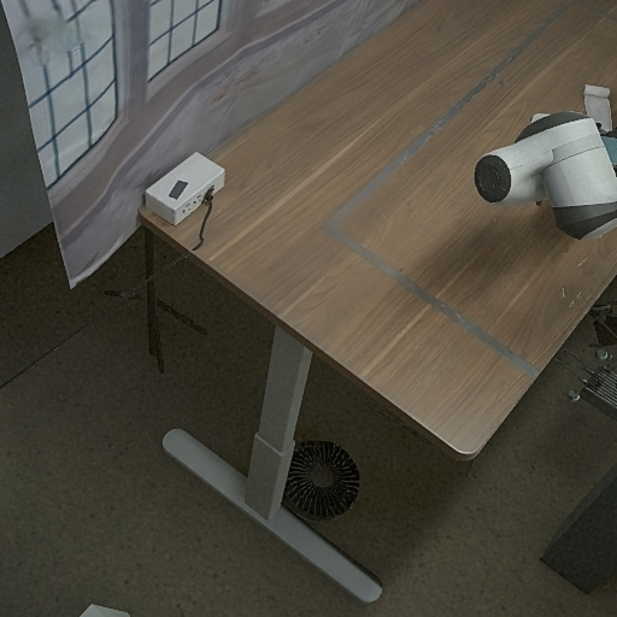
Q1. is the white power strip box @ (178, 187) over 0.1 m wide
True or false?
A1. false

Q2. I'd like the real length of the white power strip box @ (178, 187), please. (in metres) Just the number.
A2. 0.15

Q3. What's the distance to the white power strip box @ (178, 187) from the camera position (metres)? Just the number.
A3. 1.58

